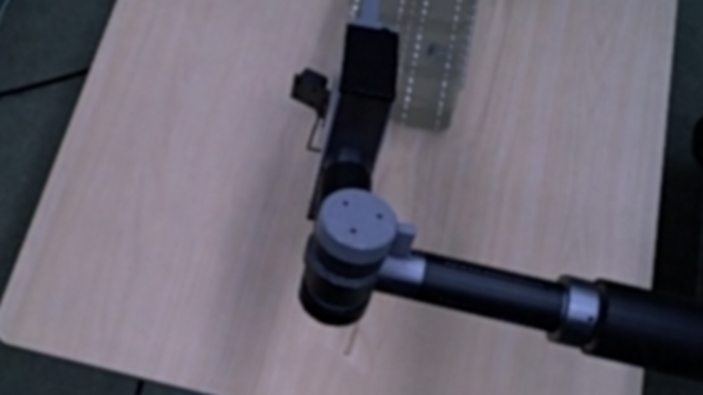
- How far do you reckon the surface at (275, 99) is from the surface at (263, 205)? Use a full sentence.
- Between the surface at (275, 99) and the surface at (263, 205), the distance is 0.123 m.
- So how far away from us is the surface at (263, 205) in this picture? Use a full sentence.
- The depth of the surface at (263, 205) is 0.932 m.
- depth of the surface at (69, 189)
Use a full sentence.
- In this image, the depth of the surface at (69, 189) is roughly 0.944 m.
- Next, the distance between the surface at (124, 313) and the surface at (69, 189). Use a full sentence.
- The surface at (124, 313) and the surface at (69, 189) sit about 0.153 m from each other.
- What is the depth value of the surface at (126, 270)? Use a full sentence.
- The surface at (126, 270) lies at roughly 0.906 m from the camera.
